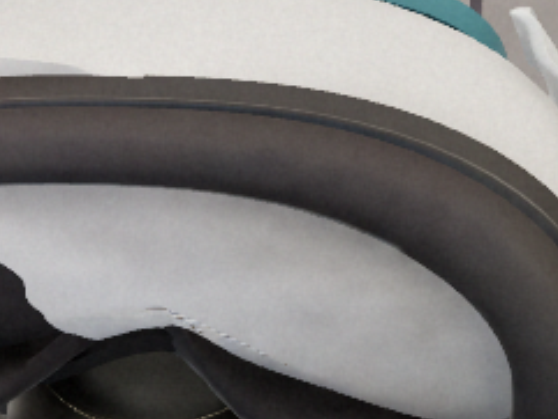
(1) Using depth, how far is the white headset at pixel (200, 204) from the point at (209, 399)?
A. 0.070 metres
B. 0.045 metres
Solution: A.
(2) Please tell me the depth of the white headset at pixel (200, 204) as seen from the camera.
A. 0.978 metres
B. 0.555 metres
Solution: A.
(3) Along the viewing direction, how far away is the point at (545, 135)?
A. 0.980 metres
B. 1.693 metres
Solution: A.
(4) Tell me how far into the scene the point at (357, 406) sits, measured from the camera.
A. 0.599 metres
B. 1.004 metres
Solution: B.
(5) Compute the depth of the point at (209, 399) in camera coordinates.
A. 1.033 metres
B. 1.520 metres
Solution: A.
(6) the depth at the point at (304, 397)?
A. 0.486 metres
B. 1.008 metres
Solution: B.
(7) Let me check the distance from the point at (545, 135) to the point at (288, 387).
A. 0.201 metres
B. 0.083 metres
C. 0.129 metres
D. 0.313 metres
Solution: B.
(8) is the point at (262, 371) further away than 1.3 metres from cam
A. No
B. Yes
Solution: A.
